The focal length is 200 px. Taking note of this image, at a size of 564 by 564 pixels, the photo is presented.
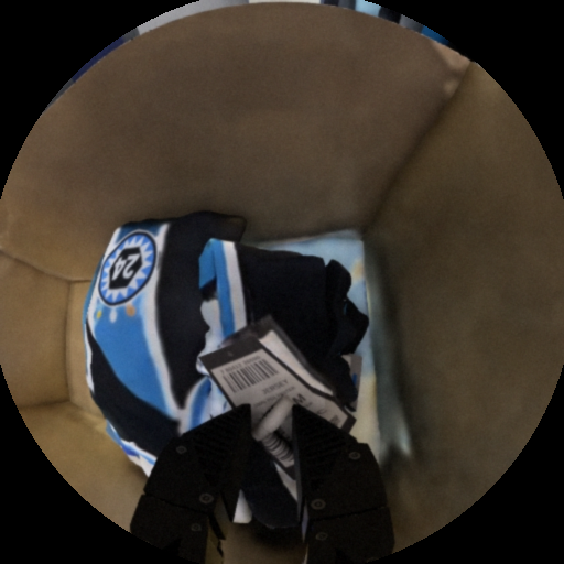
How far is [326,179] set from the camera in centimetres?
12.2

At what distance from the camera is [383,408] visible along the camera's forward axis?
145 millimetres

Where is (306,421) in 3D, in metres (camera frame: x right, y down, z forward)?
(0.012, 0.069, 0.084)

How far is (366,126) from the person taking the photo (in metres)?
0.08

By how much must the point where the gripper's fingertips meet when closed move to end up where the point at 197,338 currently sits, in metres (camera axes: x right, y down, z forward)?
(-0.051, -0.045, 0.027)

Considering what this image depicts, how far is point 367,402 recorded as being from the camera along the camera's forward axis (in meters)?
0.15

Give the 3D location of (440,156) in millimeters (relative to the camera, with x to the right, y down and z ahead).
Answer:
(84, -66, 69)

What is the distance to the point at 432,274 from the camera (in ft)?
0.32

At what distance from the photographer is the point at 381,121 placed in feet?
0.24

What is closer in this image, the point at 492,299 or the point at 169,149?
the point at 492,299

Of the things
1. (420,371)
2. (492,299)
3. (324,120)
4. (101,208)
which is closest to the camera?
(492,299)

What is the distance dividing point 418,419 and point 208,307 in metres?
0.16

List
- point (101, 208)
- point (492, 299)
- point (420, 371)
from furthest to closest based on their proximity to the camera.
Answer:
1. point (101, 208)
2. point (420, 371)
3. point (492, 299)

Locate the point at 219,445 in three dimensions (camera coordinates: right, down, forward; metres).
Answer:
(-0.026, 0.067, 0.061)

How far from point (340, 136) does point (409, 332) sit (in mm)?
131

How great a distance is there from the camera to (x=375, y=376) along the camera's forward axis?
16.6cm

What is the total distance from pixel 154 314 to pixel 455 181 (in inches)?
7.45

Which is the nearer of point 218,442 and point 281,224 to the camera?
point 218,442

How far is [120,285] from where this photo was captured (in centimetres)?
11.7

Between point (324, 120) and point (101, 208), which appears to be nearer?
point (324, 120)

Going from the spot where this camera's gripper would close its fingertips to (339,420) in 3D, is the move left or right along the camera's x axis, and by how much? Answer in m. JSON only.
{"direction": "right", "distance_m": 0.046}

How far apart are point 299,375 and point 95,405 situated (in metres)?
0.47

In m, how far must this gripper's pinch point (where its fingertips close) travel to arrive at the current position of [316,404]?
0.03

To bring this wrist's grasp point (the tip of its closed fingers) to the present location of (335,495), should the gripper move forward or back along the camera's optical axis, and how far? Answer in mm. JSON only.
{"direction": "back", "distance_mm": 63}

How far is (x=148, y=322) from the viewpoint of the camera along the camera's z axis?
11.1 centimetres

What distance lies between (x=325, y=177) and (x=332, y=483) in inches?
6.21

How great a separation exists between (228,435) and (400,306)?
0.14m
